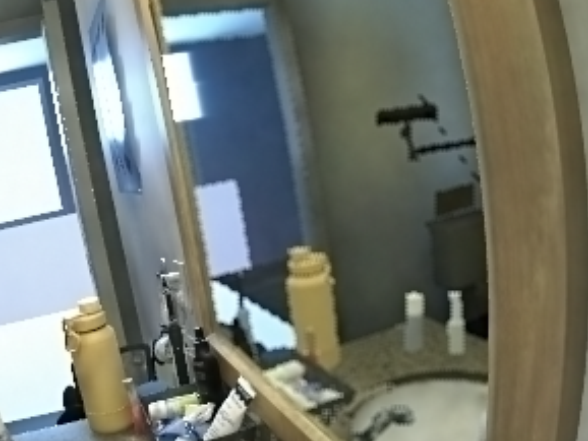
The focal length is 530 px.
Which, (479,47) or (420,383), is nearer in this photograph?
(479,47)

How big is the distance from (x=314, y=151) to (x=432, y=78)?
0.18 m

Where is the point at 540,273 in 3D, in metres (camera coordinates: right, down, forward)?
(0.134, 0.026, 0.265)

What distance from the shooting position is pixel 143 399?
0.92m

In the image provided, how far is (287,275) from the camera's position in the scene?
61.0cm

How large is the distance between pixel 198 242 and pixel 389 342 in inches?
22.54

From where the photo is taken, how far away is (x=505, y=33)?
251 mm

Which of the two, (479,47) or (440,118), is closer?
(479,47)

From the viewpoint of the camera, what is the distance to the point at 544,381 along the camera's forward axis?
27.0cm

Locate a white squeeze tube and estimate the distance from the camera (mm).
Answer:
(228, 419), 762 mm

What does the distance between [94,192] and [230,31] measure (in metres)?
1.64

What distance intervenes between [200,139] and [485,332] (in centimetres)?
58.0

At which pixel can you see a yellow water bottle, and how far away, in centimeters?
(100, 376), 87.1 centimeters

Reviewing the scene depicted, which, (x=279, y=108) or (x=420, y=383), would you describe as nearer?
(x=420, y=383)

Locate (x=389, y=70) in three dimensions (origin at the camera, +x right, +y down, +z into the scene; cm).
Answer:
(7.1, -10.6, 36.7)

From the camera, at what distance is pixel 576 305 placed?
25.6 centimetres

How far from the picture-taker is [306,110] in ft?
1.61

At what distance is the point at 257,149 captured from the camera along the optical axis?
0.61 metres

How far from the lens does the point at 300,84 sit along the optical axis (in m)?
0.49
